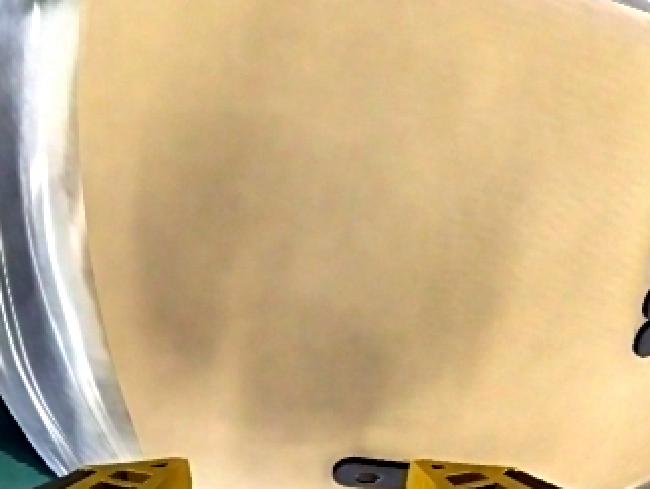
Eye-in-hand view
Operator: Should the hand be moved left or right to match up with the spot at pixel (x=273, y=393)?
Robot: left
Operator: Give the two-axis move, ignoring depth, that centers the gripper on the brown cardboard sheet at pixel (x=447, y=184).
Robot: 4.9 cm right and 9.8 cm up
Operator: fingers to the spot at pixel (x=269, y=93) how far
Robot: ~12.8 cm
Operator: How should the TCP move vertically in its camera image, up or down, to point straight at the spot at pixel (x=273, y=393)?
Robot: up
Operator: The spot at pixel (x=614, y=318) - right of the hand or not?
Robot: yes
Operator: Teleop check — nudging the hand 4 cm forward, would it still be short of the spot at pixel (x=614, y=318)?
Robot: no
Operator: In this picture, how far from the camera is the brown cardboard sheet?
Robot: ~12.2 cm
Operator: How far up or down in the gripper frame must the TCP shift to be aligned with the spot at pixel (x=614, y=318)?
Robot: 4.1 cm up
